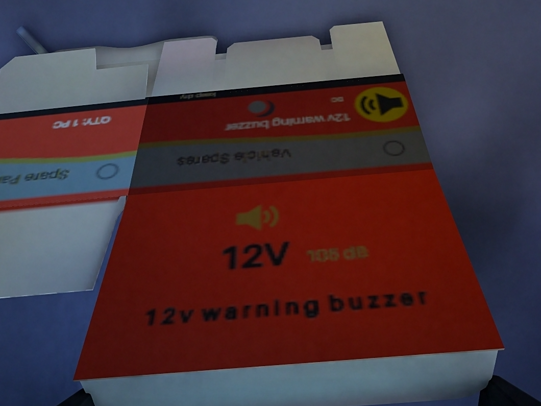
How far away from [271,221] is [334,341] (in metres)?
0.036

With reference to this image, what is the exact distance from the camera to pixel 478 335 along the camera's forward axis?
9.3 cm

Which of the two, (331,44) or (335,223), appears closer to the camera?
(335,223)

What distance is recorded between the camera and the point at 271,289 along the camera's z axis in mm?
106

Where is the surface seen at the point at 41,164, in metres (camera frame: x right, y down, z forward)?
(-0.064, -0.011, 0.146)

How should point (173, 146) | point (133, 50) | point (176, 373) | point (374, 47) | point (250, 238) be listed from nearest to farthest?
point (176, 373) → point (250, 238) → point (173, 146) → point (374, 47) → point (133, 50)

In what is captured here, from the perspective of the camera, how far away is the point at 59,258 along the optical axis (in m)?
0.126

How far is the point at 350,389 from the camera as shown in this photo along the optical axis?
0.320 feet

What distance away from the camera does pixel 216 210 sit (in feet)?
0.415

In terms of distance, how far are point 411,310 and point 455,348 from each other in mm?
11

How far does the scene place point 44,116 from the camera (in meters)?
0.161

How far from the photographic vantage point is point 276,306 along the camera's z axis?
10.3 centimetres

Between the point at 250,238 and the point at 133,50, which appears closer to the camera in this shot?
the point at 250,238

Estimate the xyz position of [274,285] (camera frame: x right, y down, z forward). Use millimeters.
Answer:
(1, 17, 107)

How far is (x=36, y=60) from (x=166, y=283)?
0.106 metres

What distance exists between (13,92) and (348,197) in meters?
0.116

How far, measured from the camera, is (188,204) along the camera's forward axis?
129mm

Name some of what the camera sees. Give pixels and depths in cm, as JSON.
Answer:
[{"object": "small pin", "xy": [27, 39], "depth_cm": 19.3}]
